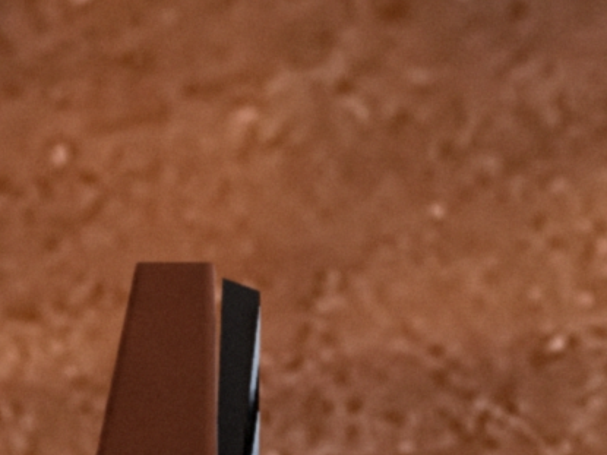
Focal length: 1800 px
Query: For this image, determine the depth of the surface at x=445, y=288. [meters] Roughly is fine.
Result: 0.24 m.
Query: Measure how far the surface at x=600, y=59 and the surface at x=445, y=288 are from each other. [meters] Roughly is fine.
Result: Close to 0.04 m.
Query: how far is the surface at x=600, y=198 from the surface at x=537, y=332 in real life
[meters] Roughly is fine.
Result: 0.02 m or so.
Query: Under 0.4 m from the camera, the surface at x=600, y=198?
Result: Yes
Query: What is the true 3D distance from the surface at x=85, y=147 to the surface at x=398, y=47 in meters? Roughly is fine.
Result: About 0.04 m.
